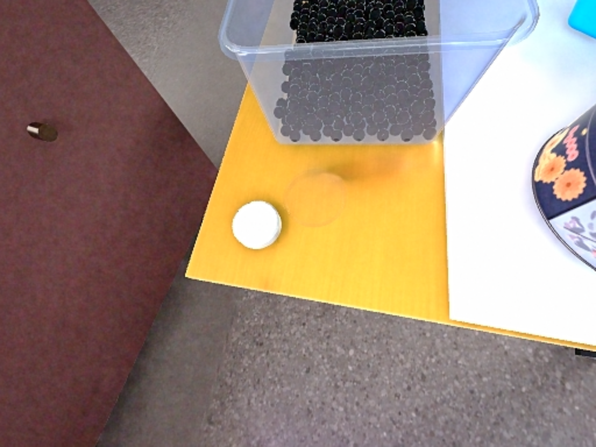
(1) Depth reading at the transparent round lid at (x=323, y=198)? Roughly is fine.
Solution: Approximately 28 cm.
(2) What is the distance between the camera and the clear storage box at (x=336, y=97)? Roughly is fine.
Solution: Approximately 23 cm.
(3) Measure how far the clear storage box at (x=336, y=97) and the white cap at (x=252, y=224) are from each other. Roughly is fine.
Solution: Approximately 15 cm.
